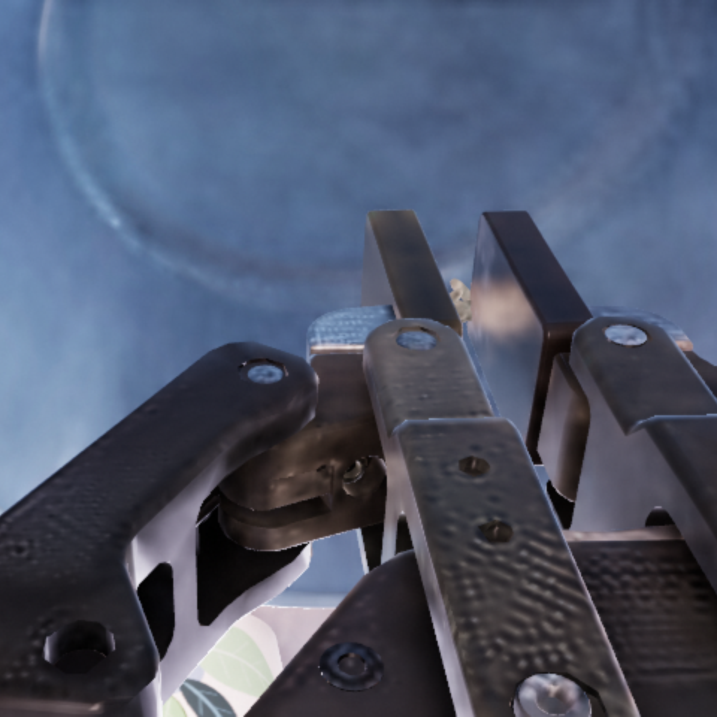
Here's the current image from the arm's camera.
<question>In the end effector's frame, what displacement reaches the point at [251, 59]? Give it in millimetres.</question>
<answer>27mm left, 19mm up and 48mm forward</answer>
